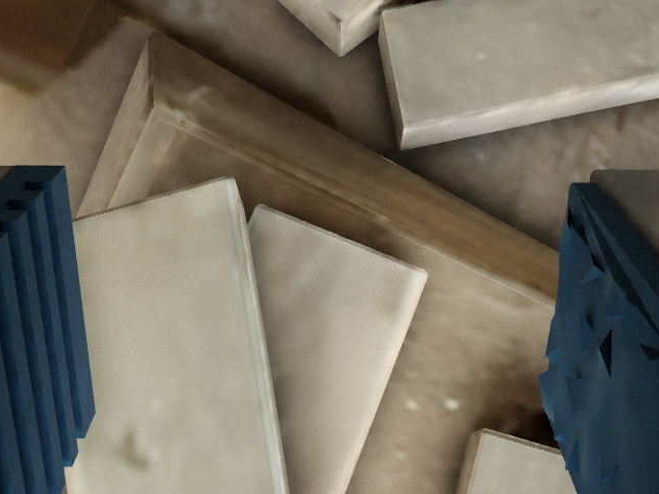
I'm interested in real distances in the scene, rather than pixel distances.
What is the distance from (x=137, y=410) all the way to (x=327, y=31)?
0.265ft

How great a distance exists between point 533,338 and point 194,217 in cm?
5.3

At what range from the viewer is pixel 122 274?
99 mm

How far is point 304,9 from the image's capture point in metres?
0.152

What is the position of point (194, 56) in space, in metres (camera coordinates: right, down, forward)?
(-0.024, -0.033, 0.154)

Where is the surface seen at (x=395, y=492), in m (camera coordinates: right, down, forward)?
(0.009, 0.033, 0.118)

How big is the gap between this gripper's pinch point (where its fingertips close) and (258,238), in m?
0.037

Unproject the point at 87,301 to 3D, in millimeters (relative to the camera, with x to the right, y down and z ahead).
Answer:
(-27, 6, 98)

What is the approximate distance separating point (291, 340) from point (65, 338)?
0.039 m

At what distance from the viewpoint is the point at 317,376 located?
0.108 meters

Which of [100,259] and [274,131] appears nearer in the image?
[100,259]

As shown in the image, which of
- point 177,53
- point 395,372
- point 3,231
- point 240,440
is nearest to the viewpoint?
point 3,231

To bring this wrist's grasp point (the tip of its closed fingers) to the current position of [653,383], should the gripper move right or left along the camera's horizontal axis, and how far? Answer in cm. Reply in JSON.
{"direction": "right", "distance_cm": 2.1}

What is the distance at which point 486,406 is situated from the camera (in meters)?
0.122

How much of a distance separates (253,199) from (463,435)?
0.045 metres

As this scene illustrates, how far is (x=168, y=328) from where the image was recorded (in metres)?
0.097

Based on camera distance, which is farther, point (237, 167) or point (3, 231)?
point (237, 167)

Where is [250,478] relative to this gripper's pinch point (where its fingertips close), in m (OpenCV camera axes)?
(-0.007, 0.020, 0.015)

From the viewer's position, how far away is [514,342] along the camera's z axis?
12.4 centimetres

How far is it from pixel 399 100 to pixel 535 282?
1.48 inches

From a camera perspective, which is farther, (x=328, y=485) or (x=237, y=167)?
(x=237, y=167)

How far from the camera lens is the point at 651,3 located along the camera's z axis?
148 mm

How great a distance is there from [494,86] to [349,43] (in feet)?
0.089

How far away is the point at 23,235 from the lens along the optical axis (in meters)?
0.063

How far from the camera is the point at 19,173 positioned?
0.071 meters

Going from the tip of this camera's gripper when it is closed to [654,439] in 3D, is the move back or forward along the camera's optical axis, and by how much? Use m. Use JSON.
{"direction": "back", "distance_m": 0.025}

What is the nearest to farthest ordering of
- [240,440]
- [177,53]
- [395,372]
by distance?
1. [240,440]
2. [395,372]
3. [177,53]
